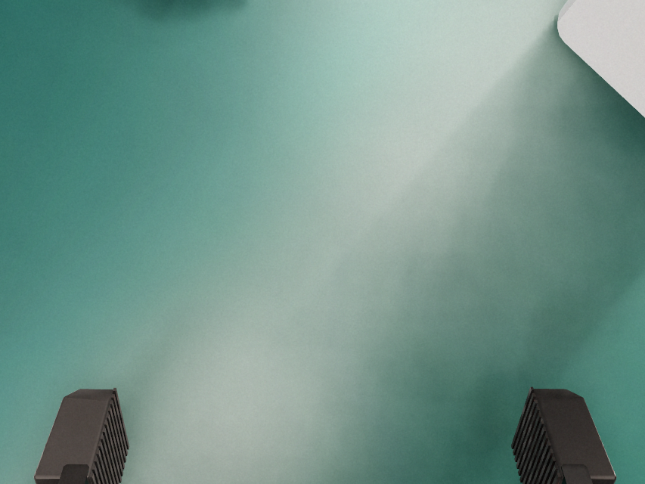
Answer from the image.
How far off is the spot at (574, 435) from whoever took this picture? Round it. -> Around 5 inches.
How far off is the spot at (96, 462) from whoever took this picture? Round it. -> Around 4 inches.
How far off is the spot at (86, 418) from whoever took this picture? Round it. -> Around 5 inches.
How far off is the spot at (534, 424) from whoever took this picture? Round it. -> Around 5 inches.
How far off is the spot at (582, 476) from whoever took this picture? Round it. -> Around 4 inches.
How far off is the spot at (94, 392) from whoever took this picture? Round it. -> Around 5 inches.
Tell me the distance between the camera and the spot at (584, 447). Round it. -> Around 4 inches.
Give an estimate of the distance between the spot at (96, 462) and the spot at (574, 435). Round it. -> Around 3 inches.
